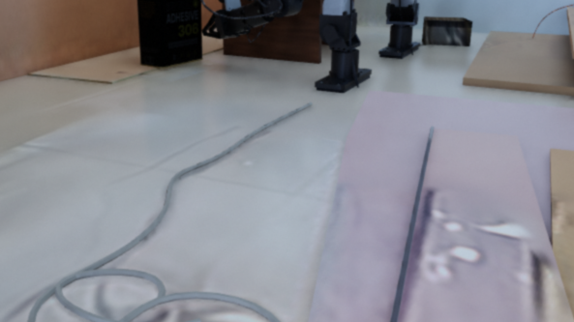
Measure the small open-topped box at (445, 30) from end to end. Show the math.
True size: about 14.1 cm
Endpoints: (423, 30), (471, 32)
Apparent size = sqrt((471 - 423)^2 + (32 - 30)^2) = 48 px
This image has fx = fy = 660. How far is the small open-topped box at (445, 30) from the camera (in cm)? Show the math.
Distance from the camera = focal length * true size / apparent size = 660 * 14.1 / 48 = 193.9 cm
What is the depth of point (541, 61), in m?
1.659
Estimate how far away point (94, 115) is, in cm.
125.3
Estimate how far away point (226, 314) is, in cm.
59.5
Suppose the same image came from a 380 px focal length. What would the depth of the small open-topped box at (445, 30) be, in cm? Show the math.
Distance from the camera = focal length * true size / apparent size = 380 * 14.1 / 48 = 111.6 cm
